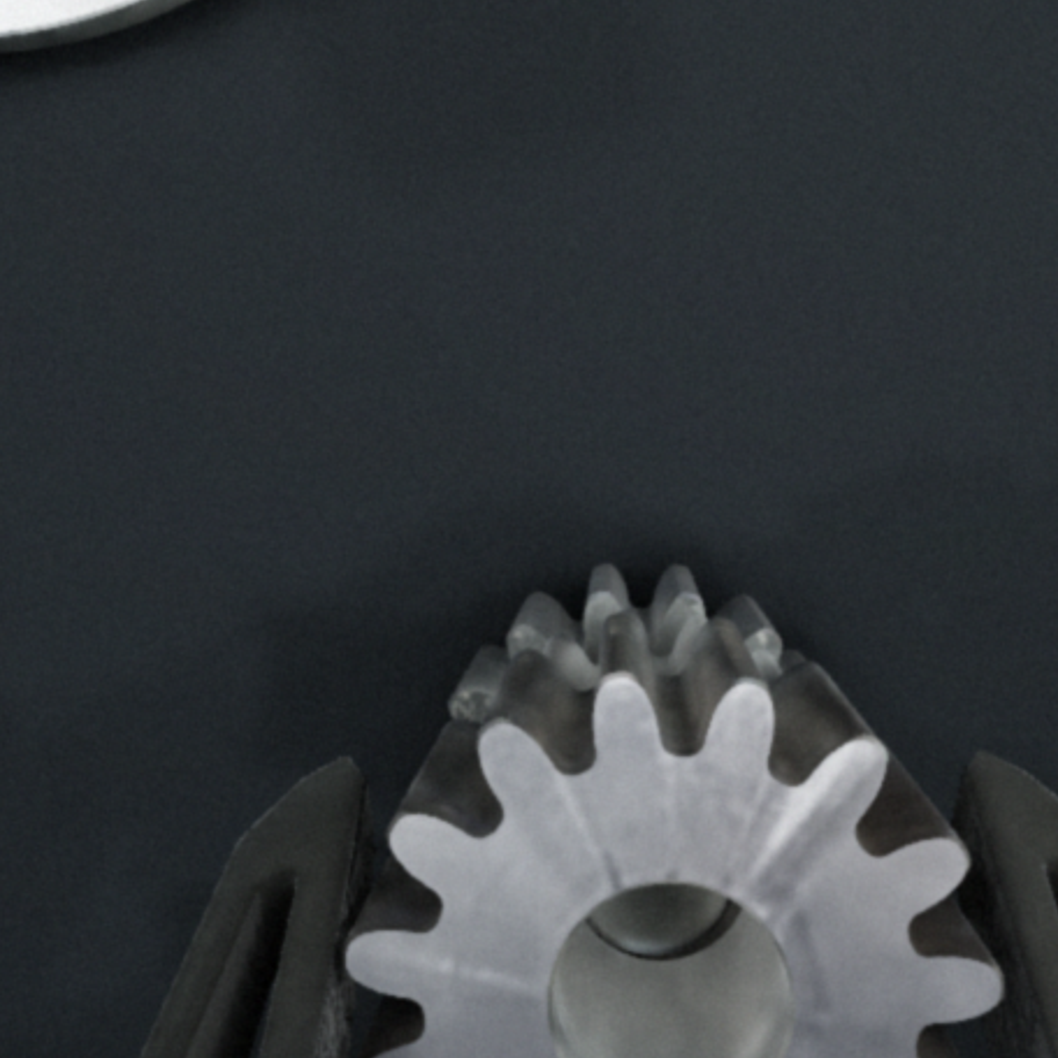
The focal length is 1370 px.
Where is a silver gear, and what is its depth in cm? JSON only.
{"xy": [722, 1047], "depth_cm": 9.4}
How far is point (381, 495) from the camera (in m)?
0.187
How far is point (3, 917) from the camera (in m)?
0.186
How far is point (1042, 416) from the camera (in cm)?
18.7
